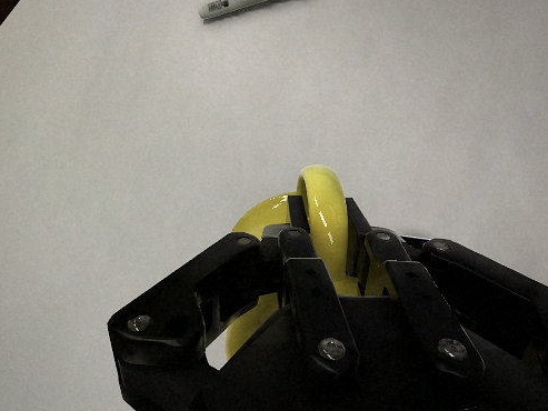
- Where along the depth axis is the spot at pixel (236, 244), counting from the camera? Use metres.
- 0.119m
- Range to the white marker seen at (211, 11)? Use metres.
- 0.379m
- The spot at pixel (242, 104) closer than the spot at pixel (137, 14)?
- Yep
- Depth to the spot at pixel (354, 261), please. Use metres.
- 0.143m
- Need to know the nearer one: the spot at pixel (296, 2) or the spot at pixel (15, 57).
- The spot at pixel (296, 2)
